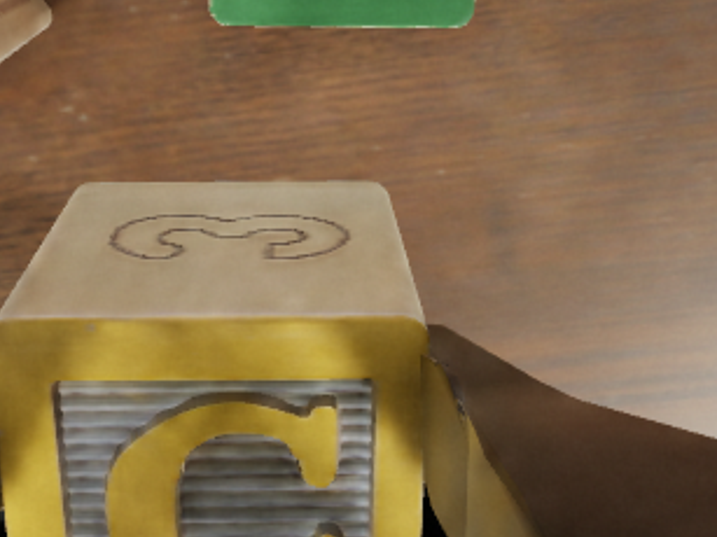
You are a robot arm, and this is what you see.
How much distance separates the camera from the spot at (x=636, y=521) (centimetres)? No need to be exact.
3
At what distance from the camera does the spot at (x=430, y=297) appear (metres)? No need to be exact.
0.16
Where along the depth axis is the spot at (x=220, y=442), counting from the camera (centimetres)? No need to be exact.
7
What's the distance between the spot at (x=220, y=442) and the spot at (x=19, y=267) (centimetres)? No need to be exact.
9
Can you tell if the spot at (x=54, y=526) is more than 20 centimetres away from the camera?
No.
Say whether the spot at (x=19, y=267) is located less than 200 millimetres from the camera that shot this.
Yes.
